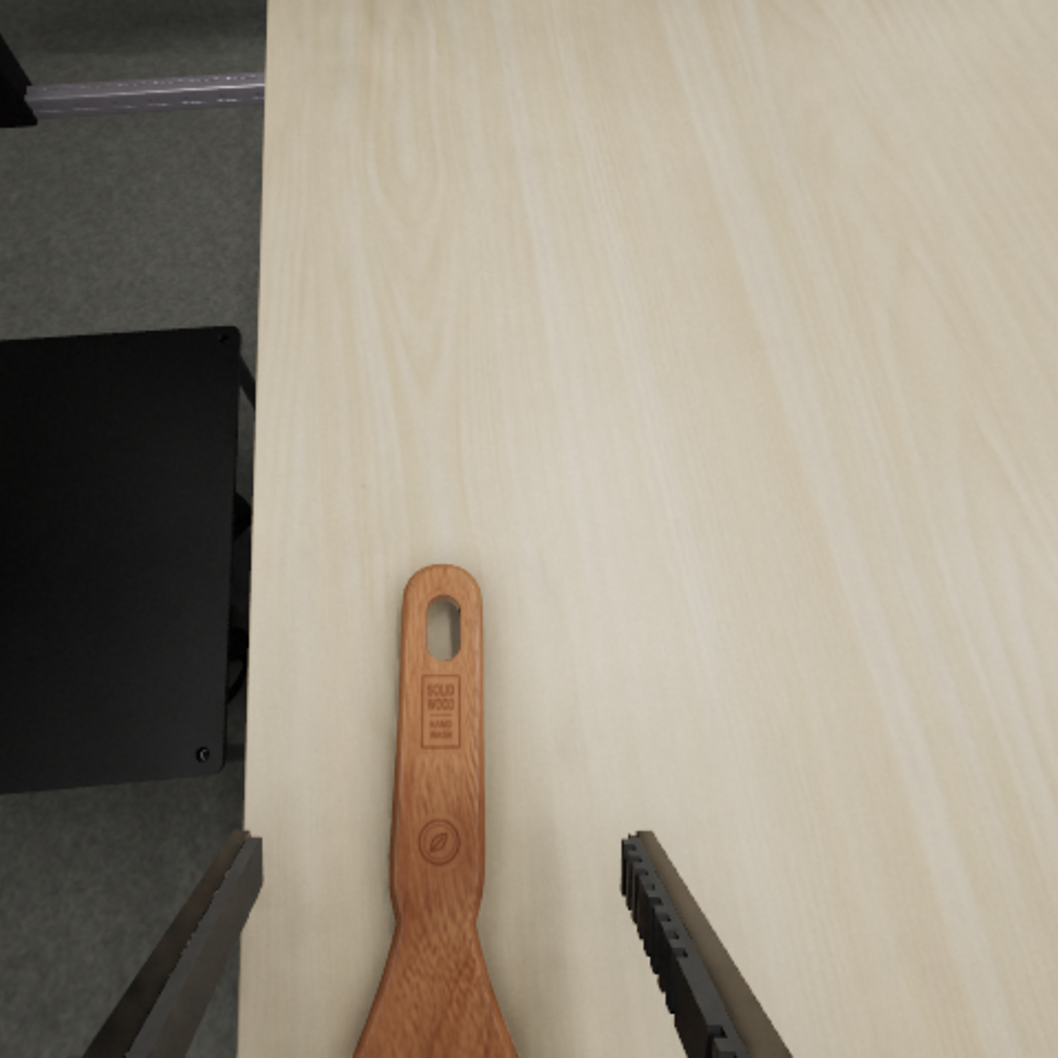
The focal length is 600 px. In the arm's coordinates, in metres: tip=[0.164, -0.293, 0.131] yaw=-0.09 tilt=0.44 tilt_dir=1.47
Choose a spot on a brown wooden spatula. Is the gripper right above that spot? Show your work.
Brown wooden spatula: at (466, 1017)
Spot straight below the gripper: (443, 838)
Gap right in the image: about 0.006 m
Gap up in the image: about -0.040 m
Image right, in the arm's axes = (cos(yaw), sin(yaw)) = (cos(-0.09), sin(-0.09)) = (0.996, -0.090)
Image up, in the arm's axes = (-sin(yaw), cos(yaw)) = (0.090, 0.996)
Move = gap right * image right + gap up * image up = 0.006 * (0.996, -0.090) + (-0.040) * (0.090, 0.996) = (0.002, -0.040) m
New position = tip + move = (0.164, -0.293) + (0.002, -0.040) = (0.166, -0.333) m
Length of the move = sqrt(0.002^2 + (-0.040)^2) = 0.040 m
Lined up (within 0.02 m)? 0.040 >= 0.02, so no
